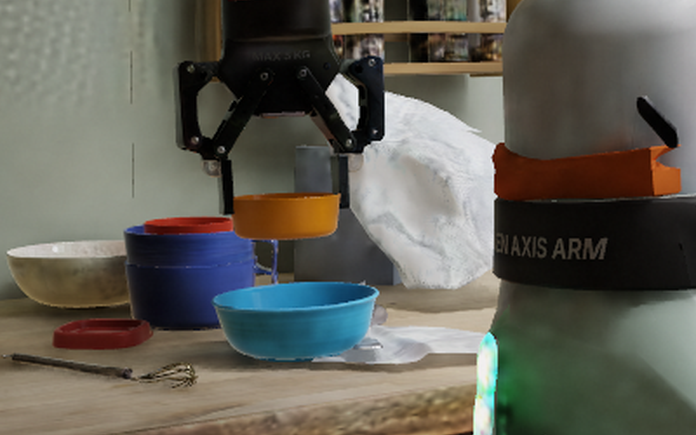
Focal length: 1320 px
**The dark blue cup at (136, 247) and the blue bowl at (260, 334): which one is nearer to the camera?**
The blue bowl

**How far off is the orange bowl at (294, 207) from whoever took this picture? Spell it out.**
Eight hundred sixty-one millimetres

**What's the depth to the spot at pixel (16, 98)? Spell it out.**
One thousand two hundred fifteen millimetres

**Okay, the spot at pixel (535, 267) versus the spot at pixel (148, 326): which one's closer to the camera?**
The spot at pixel (535, 267)

